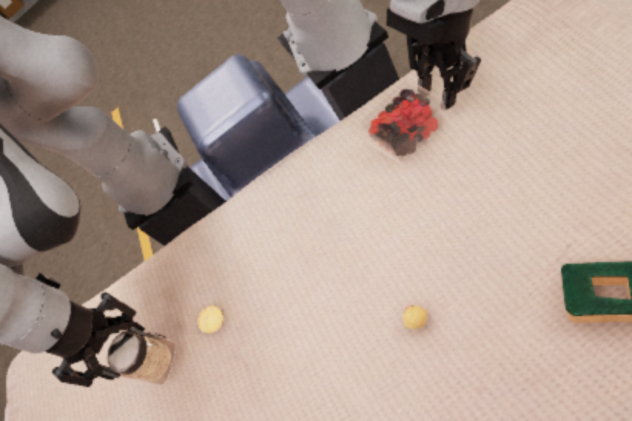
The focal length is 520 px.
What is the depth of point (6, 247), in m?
0.628
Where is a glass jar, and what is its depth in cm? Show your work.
Location: (156, 361)
Endpoints: (143, 382), (155, 333)
Span in pixels = √((155 - 143)² + (382 - 333)²) = 50 px
True span ≈ 7.7 cm
Distance from the camera = focal length · true span / span in pixels = 520 · 7.7 / 50 = 80.1 cm
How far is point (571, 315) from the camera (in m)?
0.641
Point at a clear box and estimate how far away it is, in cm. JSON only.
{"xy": [403, 154], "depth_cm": 86.6}
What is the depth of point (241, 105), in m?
1.109
